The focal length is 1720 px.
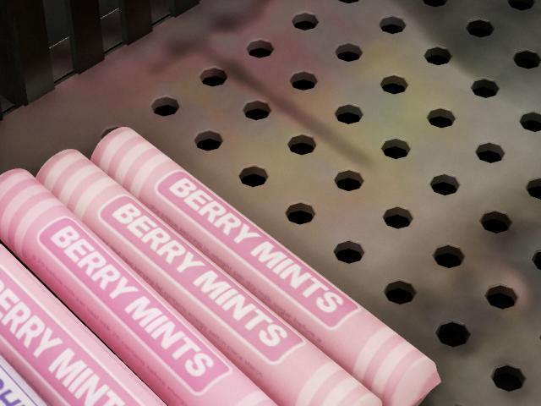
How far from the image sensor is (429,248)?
20.18 inches

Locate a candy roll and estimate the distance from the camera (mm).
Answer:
(24,223), 493 mm

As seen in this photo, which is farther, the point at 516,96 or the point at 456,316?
the point at 516,96

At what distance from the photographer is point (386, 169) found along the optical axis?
53.5cm

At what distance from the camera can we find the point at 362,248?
0.51 m

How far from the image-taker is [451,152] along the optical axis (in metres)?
0.54

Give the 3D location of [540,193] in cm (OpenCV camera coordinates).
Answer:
(8.5, -0.3, 54.5)

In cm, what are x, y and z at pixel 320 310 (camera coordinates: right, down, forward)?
(1.4, 2.9, 47.0)

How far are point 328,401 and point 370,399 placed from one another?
1.1cm

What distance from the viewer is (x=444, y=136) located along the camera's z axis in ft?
1.79

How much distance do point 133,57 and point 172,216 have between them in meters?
0.09

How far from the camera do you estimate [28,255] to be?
1.615ft

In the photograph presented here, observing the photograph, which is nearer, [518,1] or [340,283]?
[340,283]

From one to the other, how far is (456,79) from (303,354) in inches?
5.59

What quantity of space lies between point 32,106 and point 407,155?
0.399 feet

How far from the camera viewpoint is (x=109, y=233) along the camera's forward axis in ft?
1.61

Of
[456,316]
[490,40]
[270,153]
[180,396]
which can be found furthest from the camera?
[490,40]

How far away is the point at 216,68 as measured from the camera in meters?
0.57
